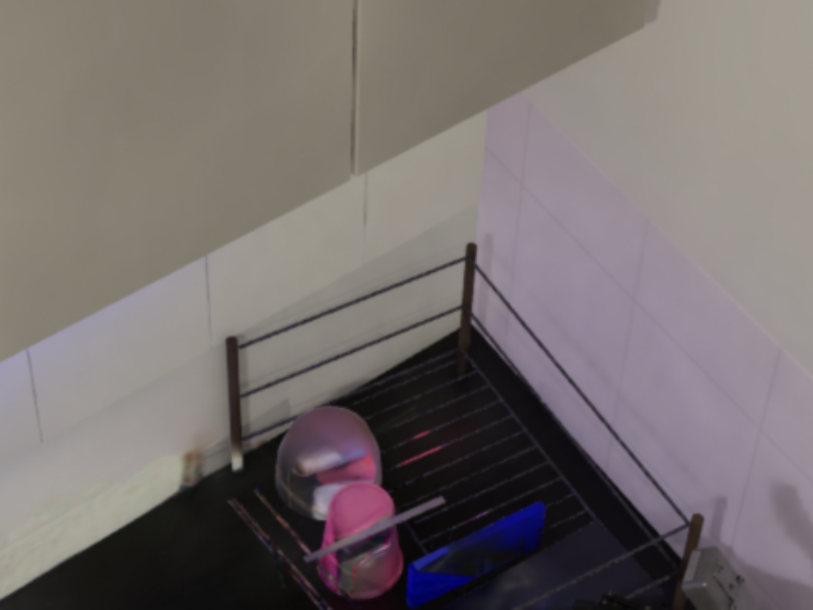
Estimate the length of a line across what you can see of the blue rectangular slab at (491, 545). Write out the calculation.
Actual size ~ 16.1 cm
Edge pixels: (406, 588), (543, 520)
Apparent size = sqrt((543 - 406)**2 + (588 - 520)**2) = 153 px
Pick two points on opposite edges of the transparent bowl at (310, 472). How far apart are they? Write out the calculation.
Actual size ~ 11.8 cm
Edge pixels: (277, 489), (370, 431)
Apparent size = sqrt((370 - 277)**2 + (489 - 431)**2) = 110 px
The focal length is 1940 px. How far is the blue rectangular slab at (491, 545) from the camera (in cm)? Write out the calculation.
Distance = focal length * actual size / apparent size = 1940 * 16.1 / 153 = 204.1 cm
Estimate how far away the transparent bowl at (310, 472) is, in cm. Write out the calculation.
Distance = focal length * actual size / apparent size = 1940 * 11.8 / 110 = 208.1 cm
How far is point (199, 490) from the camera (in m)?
2.117
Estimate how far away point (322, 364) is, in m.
2.097
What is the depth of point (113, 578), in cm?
202.7
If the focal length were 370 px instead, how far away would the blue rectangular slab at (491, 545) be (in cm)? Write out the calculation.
Distance = focal length * actual size / apparent size = 370 * 16.1 / 153 = 38.9 cm
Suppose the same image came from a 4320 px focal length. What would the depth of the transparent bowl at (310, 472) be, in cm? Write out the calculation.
Distance = focal length * actual size / apparent size = 4320 * 11.8 / 110 = 463.4 cm
